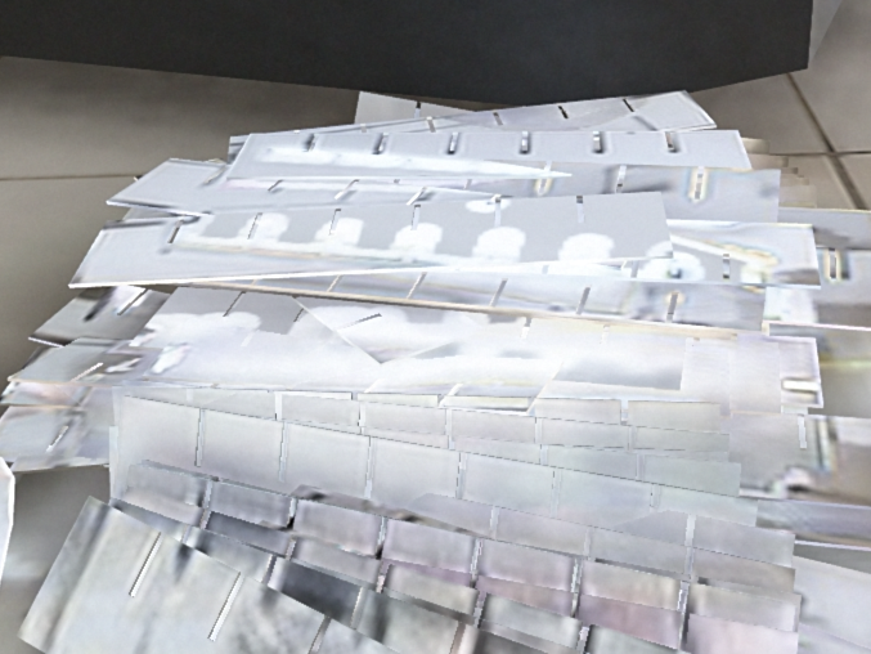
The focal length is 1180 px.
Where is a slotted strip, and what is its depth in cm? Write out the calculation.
Pixel: (551, 240)
Opposite edges: (87, 253), (667, 224)
Span in the image = sqrt((667 - 87)**2 + (253 - 224)**2) = 581 px
Real span ~ 13.8 cm
Distance from the camera = focal length * real span / span in the image = 1180 * 13.8 / 581 = 28.0 cm
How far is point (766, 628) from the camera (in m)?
0.207
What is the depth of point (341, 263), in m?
0.270
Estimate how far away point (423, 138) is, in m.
0.332
